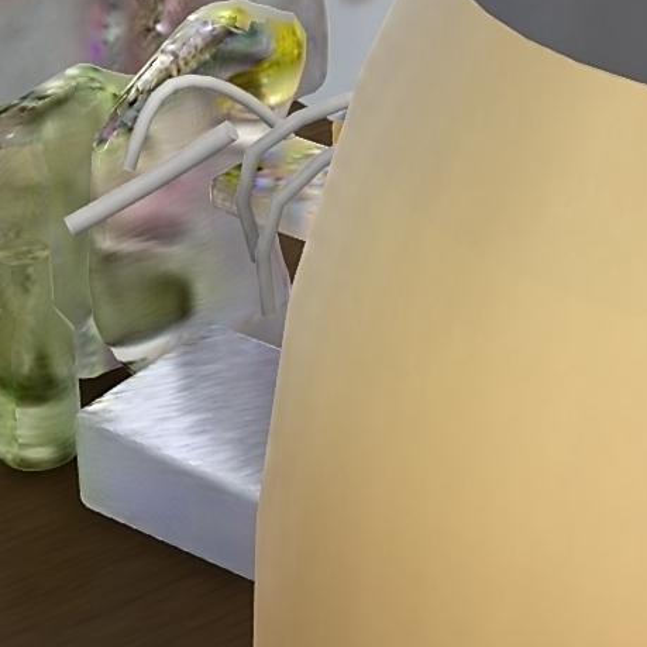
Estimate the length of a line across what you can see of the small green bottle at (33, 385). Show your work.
Real size ≈ 6.1 cm
Opposite edges: (20, 238), (41, 470)
Size in the image = sqrt((41 - 20)^2 + (470 - 238)^2) = 233 px
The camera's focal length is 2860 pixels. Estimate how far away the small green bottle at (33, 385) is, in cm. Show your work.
Distance from the camera = focal length * real size / size in the image = 2860 * 6.1 / 233 = 74.9 cm
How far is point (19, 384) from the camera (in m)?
0.71
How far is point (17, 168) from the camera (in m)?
0.72
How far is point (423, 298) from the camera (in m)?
0.34
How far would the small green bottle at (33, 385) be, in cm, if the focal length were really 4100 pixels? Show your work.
Distance from the camera = focal length * real size / size in the image = 4100 * 6.1 / 233 = 107.3 cm
